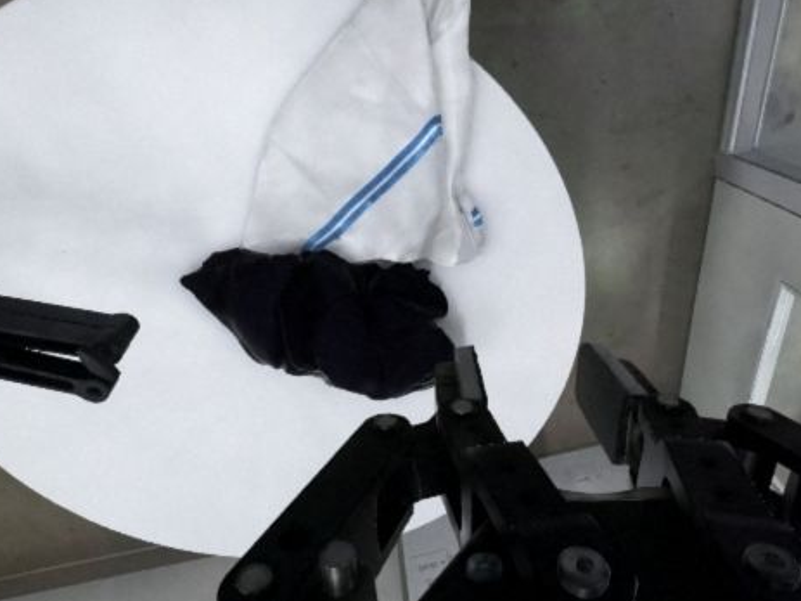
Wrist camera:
<question>Edge to edge, how wide is the black cloth? In m, please.</question>
<answer>0.155 metres wide.</answer>
<question>Please tell me how long the black cloth is. In m, please.</question>
<answer>0.313 metres end to end.</answer>
<question>Depth reading at the black cloth? In m, please.</question>
<answer>I'd say 0.593 metres.</answer>
